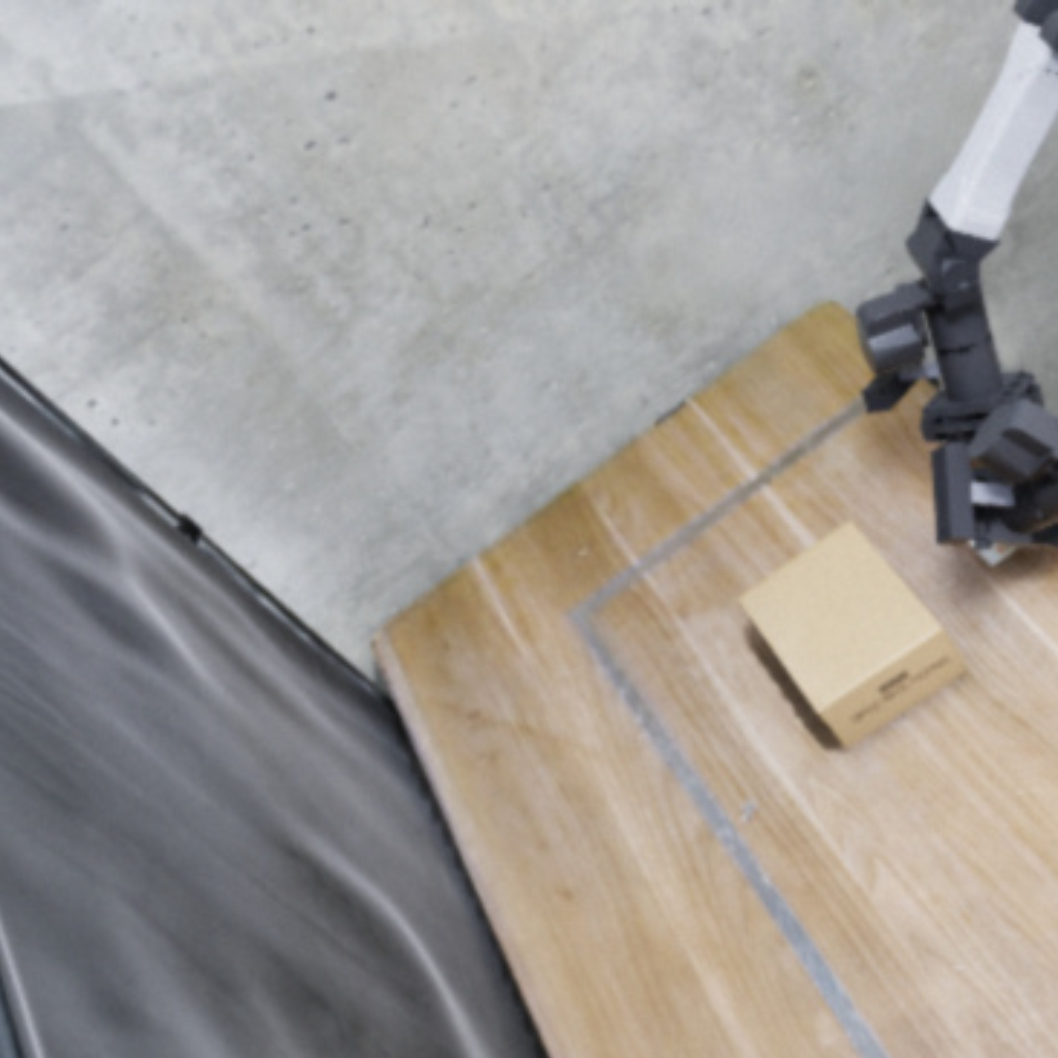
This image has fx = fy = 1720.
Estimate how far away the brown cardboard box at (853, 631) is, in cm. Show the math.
Actual span: about 14.1 cm
Edges: (792, 676), (910, 592)
Span in the image = sqrt((910 - 792)^2 + (676 - 592)^2) = 145 px
Depth = focal length * actual span / span in the image = 1720 * 14.1 / 145 = 167.3 cm
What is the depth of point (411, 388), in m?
2.089
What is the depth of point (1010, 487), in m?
1.620
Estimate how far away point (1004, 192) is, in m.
1.593
